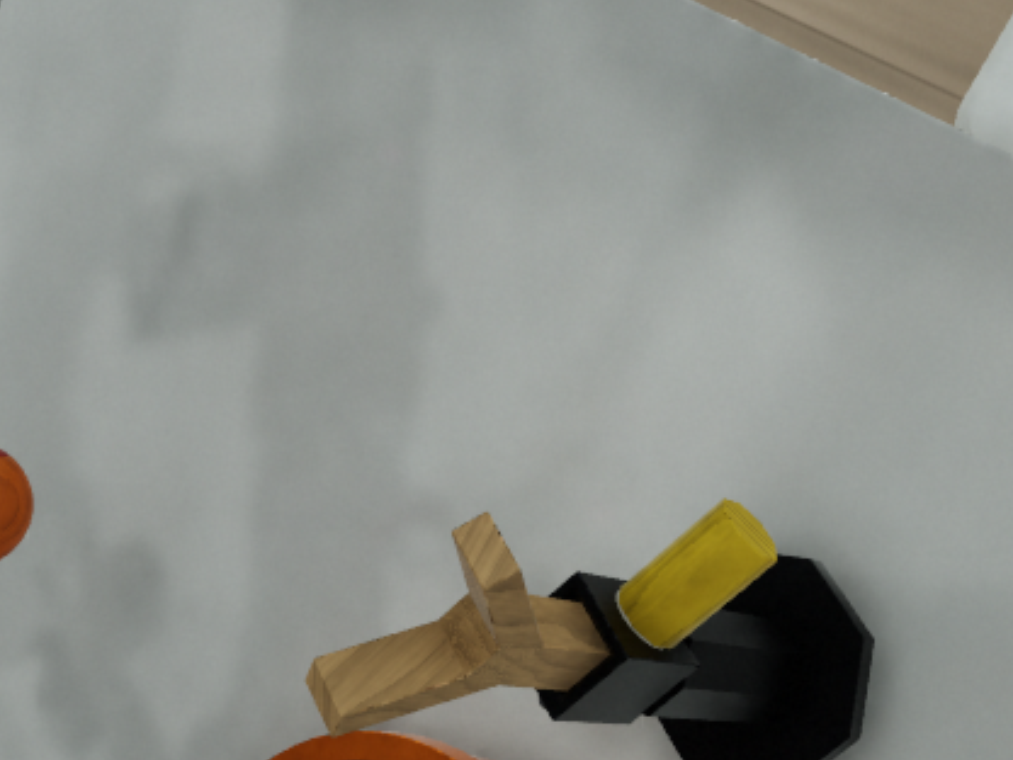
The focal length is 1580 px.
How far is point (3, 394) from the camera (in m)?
0.535
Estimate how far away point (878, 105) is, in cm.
36.7
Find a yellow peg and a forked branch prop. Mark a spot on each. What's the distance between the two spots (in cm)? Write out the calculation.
Yellow peg: pixel (744, 549), depth ~ 28.6 cm
Forked branch prop: pixel (387, 671), depth ~ 26.4 cm
Offset across the image ~ 6.5 cm
Depth offset = 28.6 - 26.4 = 2.2 cm
Distance = sqrt(offset across the image**2 + depth offset**2) = sqrt(6.5**2 + 2.2**2) = 6.9 cm
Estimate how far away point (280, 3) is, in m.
0.492
